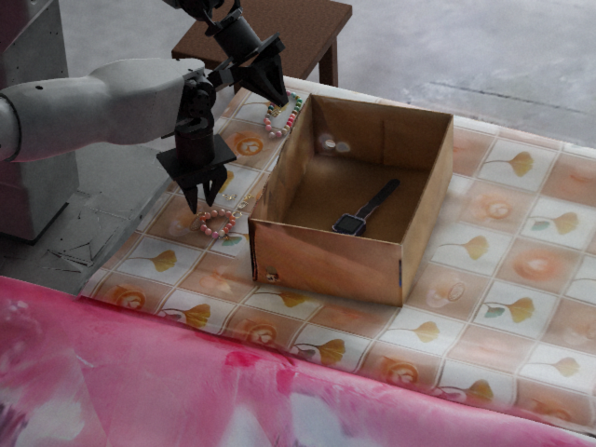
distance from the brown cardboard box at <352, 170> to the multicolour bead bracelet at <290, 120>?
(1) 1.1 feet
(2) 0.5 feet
2
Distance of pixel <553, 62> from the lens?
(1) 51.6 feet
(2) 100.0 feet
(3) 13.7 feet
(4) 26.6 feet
3
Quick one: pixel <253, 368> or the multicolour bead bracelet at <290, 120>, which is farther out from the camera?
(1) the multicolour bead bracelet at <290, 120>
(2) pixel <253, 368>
1
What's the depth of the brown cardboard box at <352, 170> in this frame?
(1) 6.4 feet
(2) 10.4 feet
2
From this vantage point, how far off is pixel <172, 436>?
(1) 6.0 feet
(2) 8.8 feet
2
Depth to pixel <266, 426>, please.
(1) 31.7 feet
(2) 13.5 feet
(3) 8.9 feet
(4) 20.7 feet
3
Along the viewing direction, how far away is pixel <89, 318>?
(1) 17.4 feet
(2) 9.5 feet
2
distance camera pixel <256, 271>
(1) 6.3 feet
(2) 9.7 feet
2
